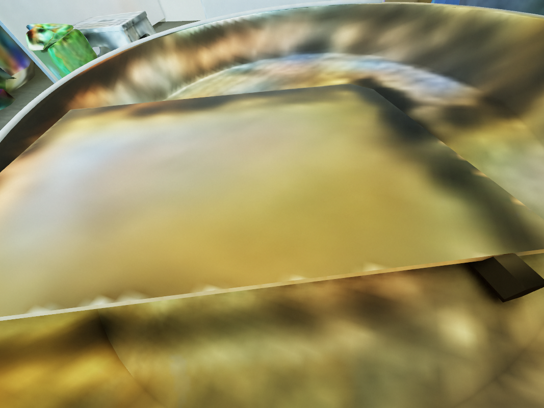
[request] i need the depth for the spot at 82,225
(in millimeters) Leave out the unit.
[reply] 62
[request] How far off is the spot at 82,225 from the tan card at 239,163? (in millimeters) Leave out the unit.
[reply] 48
[request] Report the point-to-point distance between the spot at 475,115 and the spot at 48,148. (in millimeters) Leave out the unit.
[reply] 174
